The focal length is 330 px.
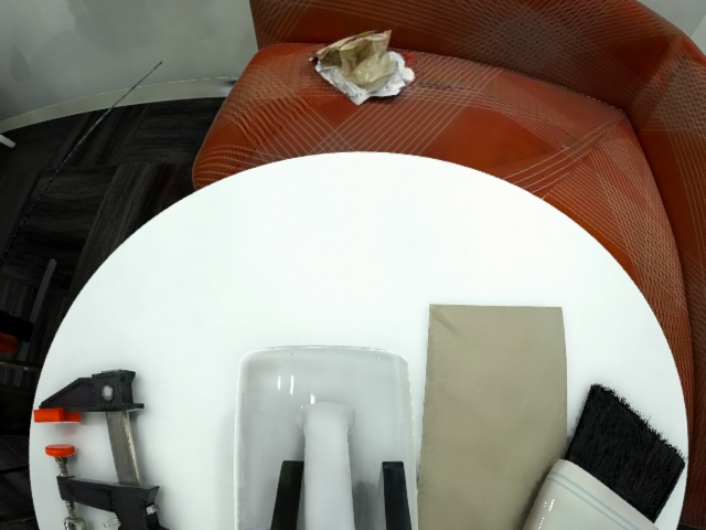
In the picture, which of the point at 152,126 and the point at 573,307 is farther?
the point at 152,126

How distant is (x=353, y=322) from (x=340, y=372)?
0.09 meters

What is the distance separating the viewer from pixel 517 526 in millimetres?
155

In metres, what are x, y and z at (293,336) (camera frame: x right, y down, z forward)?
(-0.038, 0.046, 0.208)

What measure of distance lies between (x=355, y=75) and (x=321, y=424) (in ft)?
2.43

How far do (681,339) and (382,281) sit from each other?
749 millimetres

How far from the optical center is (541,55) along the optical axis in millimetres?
683

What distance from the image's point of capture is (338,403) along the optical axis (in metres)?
0.11

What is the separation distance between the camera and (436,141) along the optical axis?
60.9cm

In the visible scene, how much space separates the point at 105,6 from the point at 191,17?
0.41m

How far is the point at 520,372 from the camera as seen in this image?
0.644 feet

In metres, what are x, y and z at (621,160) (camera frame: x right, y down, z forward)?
(0.694, -0.269, 0.634)

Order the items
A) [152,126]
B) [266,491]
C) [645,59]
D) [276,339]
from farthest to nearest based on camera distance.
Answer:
[152,126], [645,59], [276,339], [266,491]

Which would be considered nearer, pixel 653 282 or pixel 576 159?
pixel 653 282

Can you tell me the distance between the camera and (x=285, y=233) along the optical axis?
235mm

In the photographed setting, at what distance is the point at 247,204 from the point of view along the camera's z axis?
0.24 meters

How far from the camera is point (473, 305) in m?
0.21
